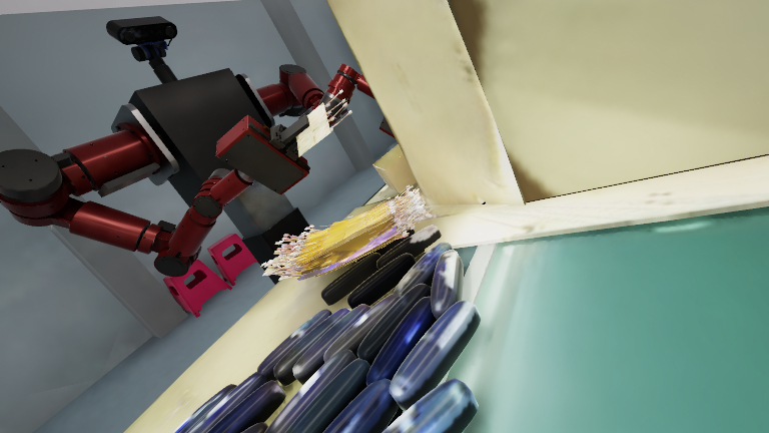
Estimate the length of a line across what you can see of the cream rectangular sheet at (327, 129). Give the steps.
Actual size ~ 11.9 cm
Opposite edges: (298, 152), (352, 111)
Size in pixels = sqrt((352 - 298)**2 + (152 - 111)**2) = 68 px
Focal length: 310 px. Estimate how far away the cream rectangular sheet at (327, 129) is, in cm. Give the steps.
Distance from the camera = focal length * actual size / size in pixels = 310 * 11.9 / 68 = 54.2 cm
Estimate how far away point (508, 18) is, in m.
0.32
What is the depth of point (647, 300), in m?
0.24
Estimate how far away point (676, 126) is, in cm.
30.4
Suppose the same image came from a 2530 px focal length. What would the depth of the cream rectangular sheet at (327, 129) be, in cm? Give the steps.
Distance from the camera = focal length * actual size / size in pixels = 2530 * 11.9 / 68 = 442.8 cm
